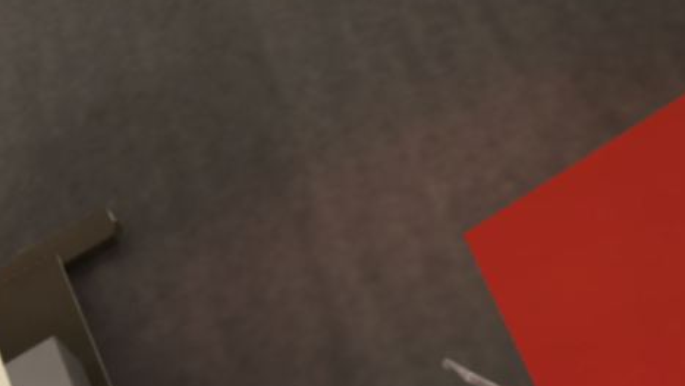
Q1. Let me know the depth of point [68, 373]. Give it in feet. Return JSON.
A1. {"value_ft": 4.2}

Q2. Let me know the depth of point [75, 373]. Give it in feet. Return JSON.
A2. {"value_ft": 4.3}

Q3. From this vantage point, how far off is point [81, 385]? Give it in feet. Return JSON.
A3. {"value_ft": 4.3}

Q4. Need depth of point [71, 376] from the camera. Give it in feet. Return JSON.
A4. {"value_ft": 4.2}

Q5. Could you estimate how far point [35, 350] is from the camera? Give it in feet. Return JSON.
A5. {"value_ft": 4.4}

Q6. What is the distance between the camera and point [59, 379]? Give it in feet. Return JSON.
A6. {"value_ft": 4.2}

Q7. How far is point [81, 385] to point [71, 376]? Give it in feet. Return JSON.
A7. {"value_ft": 0.1}

